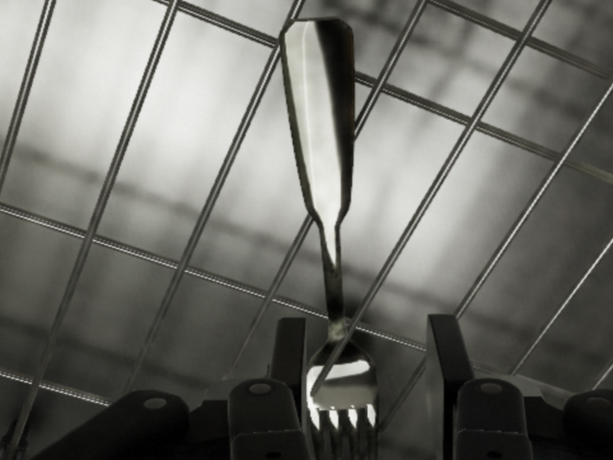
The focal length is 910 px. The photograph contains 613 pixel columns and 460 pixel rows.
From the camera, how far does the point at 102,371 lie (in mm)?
310

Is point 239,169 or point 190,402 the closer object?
point 239,169

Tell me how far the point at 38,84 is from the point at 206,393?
120mm

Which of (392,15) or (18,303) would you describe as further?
(18,303)

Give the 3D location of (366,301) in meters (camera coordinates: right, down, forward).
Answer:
(0.018, 0.021, 0.267)

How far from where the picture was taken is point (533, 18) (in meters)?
0.217

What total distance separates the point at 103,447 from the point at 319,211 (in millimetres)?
106

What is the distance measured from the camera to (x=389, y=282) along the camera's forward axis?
0.290 m

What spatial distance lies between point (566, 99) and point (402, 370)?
0.357ft

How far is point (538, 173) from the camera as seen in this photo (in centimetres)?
26.8

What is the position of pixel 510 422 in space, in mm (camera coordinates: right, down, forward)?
(35, 33, 153)

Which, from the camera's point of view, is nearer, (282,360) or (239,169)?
(282,360)

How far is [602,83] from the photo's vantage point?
0.252 metres

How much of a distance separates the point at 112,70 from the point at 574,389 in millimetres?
187

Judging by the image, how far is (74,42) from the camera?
0.248m

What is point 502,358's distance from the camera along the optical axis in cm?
30.6

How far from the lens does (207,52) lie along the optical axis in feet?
0.817

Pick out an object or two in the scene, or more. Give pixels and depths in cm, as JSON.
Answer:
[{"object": "fork", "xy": [323, 174], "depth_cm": 23.4}]
